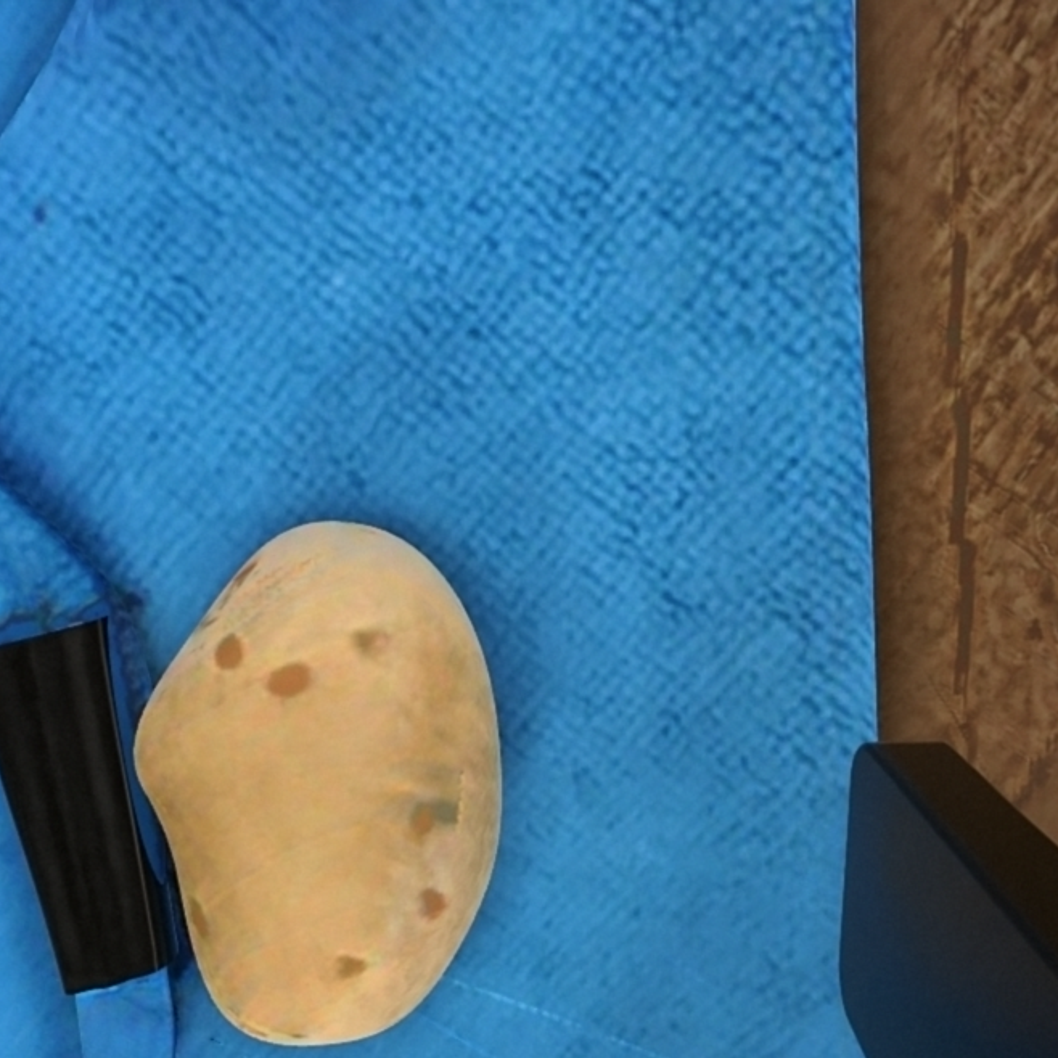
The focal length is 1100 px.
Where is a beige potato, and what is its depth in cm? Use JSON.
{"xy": [360, 873], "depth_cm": 11.1}
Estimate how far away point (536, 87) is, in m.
0.126
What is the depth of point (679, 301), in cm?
12.9
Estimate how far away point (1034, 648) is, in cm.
15.1
